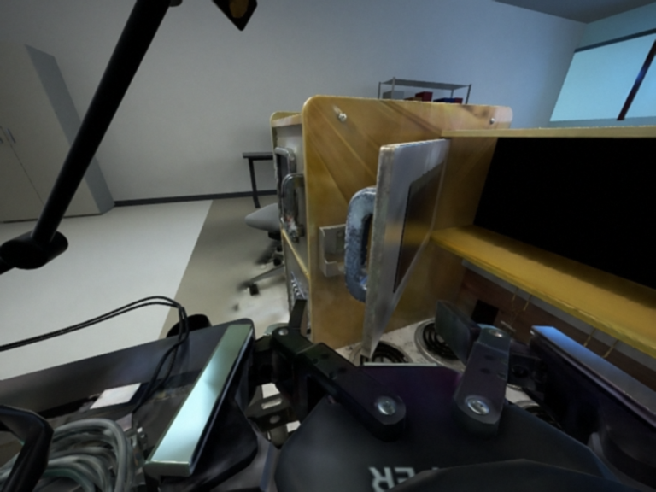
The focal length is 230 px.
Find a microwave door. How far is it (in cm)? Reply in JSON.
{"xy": [400, 248], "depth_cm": 20.4}
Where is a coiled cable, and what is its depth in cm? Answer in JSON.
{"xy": [96, 473], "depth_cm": 15.6}
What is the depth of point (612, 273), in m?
0.309
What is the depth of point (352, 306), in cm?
45.4
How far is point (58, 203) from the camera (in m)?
0.240
